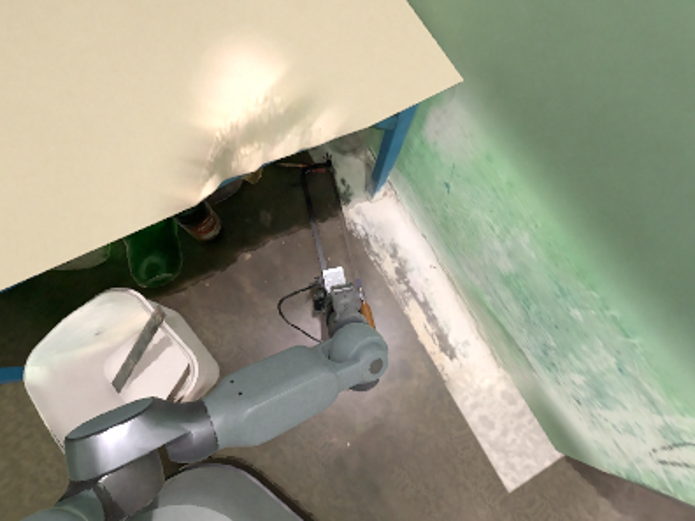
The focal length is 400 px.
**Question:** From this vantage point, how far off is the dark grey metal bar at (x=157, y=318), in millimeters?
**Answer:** 671 mm

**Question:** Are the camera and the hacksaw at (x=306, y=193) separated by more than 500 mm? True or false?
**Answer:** true

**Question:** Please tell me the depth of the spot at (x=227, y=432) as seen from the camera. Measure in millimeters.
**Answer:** 518 mm

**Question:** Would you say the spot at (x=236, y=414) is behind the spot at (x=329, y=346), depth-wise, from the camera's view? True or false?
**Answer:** false

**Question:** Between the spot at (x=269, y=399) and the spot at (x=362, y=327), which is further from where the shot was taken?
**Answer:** the spot at (x=362, y=327)

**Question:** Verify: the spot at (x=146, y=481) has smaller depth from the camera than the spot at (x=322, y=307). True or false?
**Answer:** true

